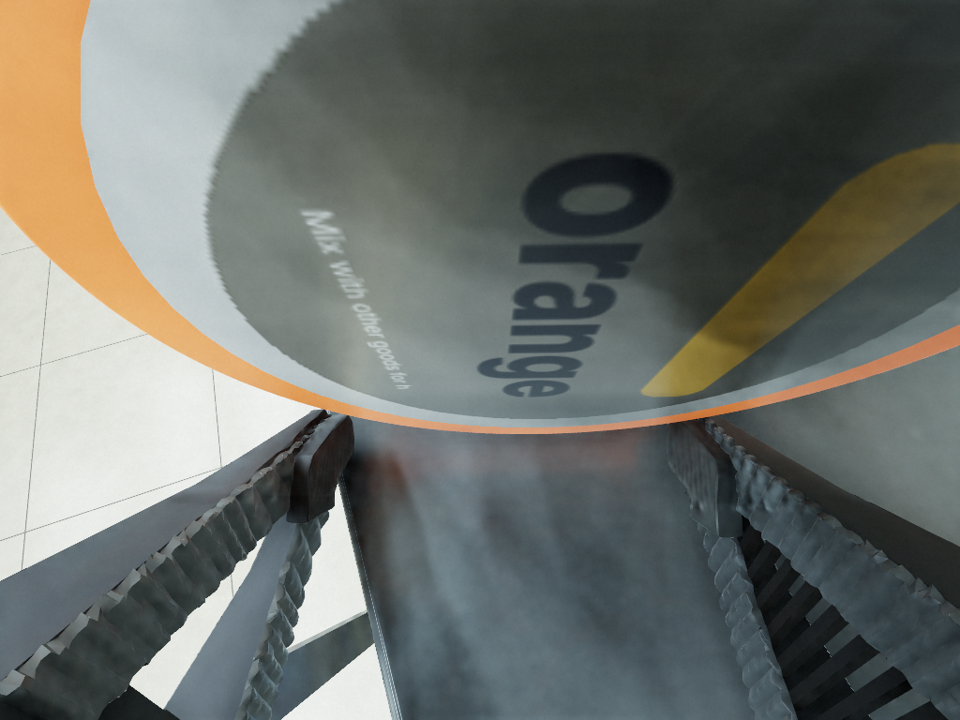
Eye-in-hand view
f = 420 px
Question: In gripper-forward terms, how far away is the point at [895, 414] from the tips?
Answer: 1.3 cm.

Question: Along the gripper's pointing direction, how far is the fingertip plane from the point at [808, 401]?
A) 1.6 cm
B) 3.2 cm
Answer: A

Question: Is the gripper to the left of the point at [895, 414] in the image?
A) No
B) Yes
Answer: B

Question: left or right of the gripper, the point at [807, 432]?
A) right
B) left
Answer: A

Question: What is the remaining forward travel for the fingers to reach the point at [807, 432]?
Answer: 0.8 cm.

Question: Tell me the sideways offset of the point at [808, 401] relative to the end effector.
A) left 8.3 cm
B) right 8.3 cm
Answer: B

